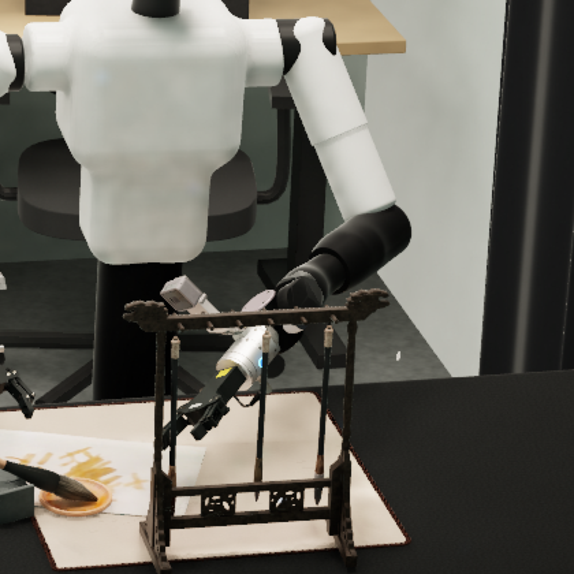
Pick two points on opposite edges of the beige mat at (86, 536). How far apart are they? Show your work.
True size ≈ 13.9 cm
Opposite edges: (39, 540), (140, 533)
Size in the image = √((140 - 39)² + (540 - 533)²) = 101 px
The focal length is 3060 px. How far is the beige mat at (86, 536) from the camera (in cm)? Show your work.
Distance = focal length · true size / size in the image = 3060 · 13.9 / 101 = 421.1 cm
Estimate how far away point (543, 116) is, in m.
5.48
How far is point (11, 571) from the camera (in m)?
4.04
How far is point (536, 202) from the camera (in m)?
5.55
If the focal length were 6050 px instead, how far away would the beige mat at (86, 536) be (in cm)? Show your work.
Distance = focal length · true size / size in the image = 6050 · 13.9 / 101 = 832.6 cm
